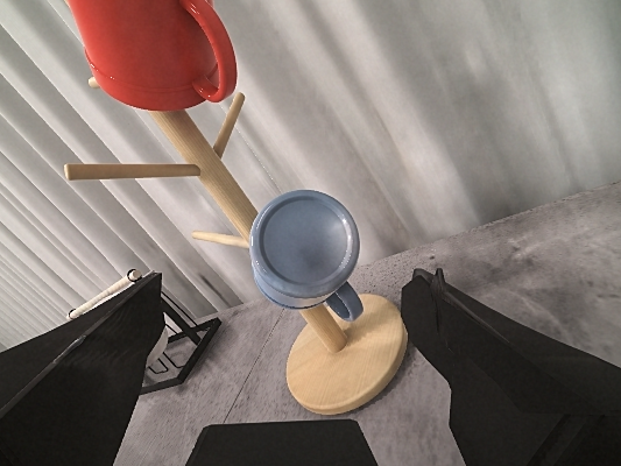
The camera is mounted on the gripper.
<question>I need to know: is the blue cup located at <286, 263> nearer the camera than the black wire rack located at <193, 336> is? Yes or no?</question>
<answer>yes</answer>
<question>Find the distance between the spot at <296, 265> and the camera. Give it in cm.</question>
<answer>15.7 cm</answer>
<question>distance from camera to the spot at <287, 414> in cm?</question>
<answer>26.8 cm</answer>
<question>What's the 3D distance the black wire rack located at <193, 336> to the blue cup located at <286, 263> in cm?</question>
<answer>40.6 cm</answer>
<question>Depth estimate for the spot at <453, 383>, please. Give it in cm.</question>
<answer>8.9 cm</answer>
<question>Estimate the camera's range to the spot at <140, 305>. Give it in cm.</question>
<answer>9.2 cm</answer>
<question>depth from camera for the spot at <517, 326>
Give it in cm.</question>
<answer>8.0 cm</answer>
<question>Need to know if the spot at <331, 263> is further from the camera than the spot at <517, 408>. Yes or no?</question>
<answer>yes</answer>
